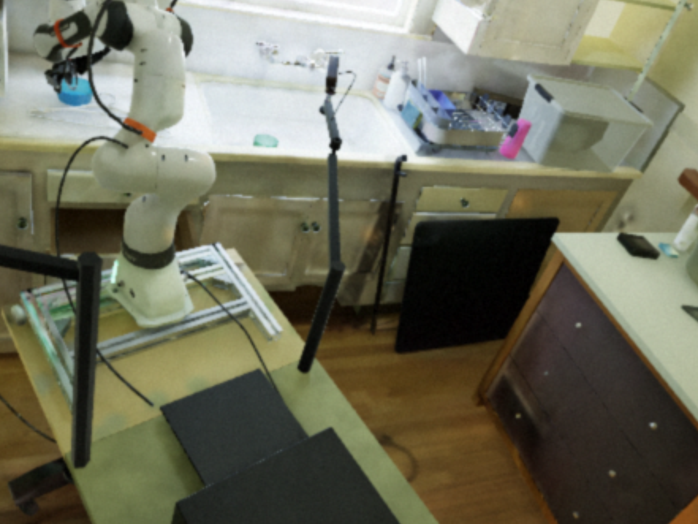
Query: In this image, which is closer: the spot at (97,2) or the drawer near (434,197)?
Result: The spot at (97,2)
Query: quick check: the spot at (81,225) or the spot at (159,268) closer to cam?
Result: The spot at (159,268)
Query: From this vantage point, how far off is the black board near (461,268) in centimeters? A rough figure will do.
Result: 278 cm
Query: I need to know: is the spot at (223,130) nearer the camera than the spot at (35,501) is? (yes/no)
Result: No
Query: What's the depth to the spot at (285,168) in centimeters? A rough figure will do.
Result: 226 cm
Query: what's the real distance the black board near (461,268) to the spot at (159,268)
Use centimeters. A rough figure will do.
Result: 153 cm
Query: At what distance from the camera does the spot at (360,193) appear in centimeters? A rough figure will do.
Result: 245 cm
